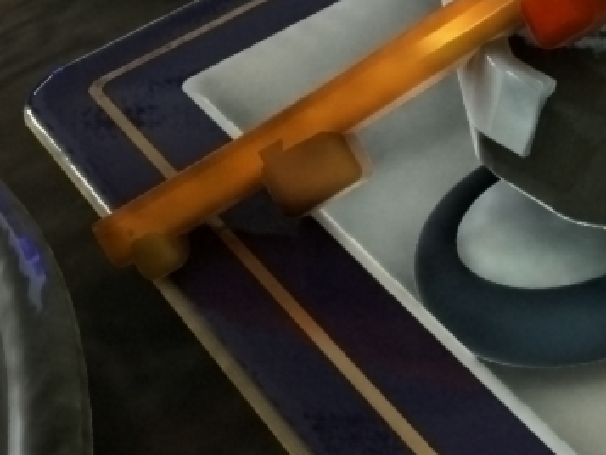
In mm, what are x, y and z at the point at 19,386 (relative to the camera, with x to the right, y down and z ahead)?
(-22, 13, 143)

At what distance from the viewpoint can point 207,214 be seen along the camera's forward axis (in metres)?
0.190

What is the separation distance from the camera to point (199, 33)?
236 millimetres

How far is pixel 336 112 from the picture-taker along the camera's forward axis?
185 mm

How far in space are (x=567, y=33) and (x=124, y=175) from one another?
62 millimetres

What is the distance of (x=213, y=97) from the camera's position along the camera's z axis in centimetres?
22.8

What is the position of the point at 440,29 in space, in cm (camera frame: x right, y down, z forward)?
(1.4, -2.0, 18.0)

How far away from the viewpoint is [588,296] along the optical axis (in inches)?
7.35

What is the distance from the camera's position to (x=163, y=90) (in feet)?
0.747

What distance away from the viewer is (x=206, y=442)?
209mm

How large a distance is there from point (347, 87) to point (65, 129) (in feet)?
0.175

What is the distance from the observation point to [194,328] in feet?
0.607

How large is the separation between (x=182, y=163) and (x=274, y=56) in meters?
0.026

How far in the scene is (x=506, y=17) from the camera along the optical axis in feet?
0.581

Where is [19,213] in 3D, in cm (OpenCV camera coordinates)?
(-2.7, -0.1, 17.0)
